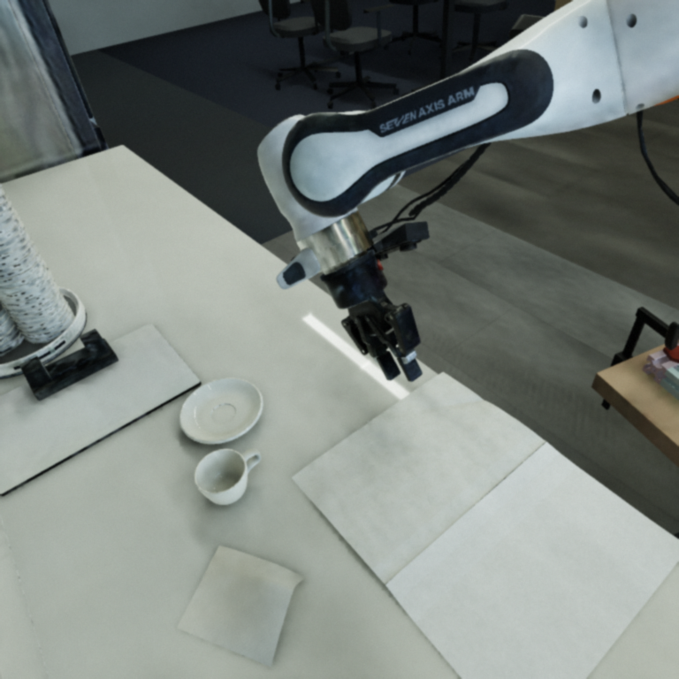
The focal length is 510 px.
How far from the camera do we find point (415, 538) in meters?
0.589

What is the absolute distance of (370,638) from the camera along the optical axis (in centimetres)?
52.3

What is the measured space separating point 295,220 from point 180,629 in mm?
476

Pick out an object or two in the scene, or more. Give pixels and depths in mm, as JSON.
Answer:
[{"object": "white flat board", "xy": [139, 371], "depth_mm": 834}, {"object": "small white cup", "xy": [219, 475], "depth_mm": 670}, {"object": "small white saucer", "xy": [216, 407], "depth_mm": 763}, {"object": "folded white paper", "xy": [606, 551], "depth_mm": 567}, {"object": "black stand", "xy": [52, 377], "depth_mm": 810}, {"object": "small off-white square sheet", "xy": [240, 599], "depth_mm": 550}]

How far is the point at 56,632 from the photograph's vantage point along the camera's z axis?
0.552 m

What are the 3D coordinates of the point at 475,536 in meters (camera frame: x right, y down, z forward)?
(0.157, 0.227, 0.590)

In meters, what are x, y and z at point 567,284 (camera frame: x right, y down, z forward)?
(1.019, -0.247, 2.287)

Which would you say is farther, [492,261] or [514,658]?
[492,261]

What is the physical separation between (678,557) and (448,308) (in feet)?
5.647

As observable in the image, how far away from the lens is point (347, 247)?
2.021 feet

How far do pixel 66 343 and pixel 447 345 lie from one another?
58.38 inches

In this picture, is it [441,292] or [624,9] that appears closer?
[624,9]

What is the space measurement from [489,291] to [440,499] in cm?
180.8

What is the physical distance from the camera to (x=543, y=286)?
90.21 inches

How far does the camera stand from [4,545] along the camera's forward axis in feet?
2.028

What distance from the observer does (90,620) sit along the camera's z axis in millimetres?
559

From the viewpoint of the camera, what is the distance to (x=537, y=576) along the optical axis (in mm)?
552

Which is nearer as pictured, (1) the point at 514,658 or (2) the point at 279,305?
(1) the point at 514,658
